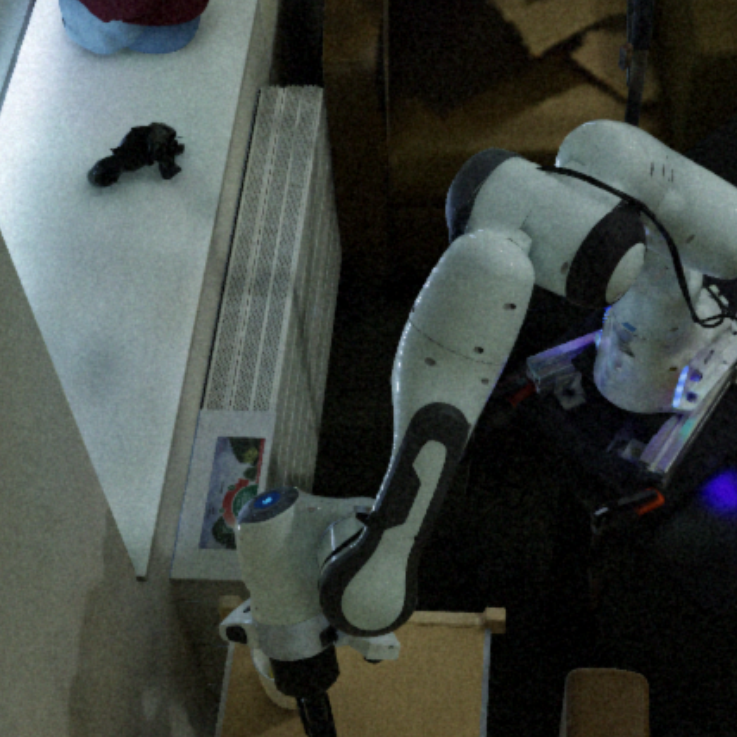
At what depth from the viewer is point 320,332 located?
278.9cm

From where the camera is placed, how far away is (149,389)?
2.146 meters

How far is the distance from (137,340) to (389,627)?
85.0 centimetres

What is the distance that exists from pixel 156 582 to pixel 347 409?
102.5 centimetres

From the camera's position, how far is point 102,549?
5.912 feet

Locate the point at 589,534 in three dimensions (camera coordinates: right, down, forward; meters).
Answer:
(0.336, 0.252, 2.253)

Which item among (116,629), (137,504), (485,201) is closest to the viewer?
(485,201)

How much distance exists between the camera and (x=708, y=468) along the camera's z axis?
2.034m

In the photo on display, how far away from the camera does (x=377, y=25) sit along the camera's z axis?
271.7cm

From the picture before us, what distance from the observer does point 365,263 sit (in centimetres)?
308.8

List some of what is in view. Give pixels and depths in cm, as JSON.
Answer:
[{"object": "light blue cap", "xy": [156, 37], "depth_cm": 258.0}]

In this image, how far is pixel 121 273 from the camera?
89.99 inches

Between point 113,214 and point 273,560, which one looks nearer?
point 273,560

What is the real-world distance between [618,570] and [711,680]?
27.2 centimetres

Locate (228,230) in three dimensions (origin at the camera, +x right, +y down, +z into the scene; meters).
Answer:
(-0.237, -0.234, 2.533)

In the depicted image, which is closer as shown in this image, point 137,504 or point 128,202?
point 137,504

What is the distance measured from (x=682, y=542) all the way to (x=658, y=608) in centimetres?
78.5

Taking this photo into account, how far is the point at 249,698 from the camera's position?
192.7 centimetres
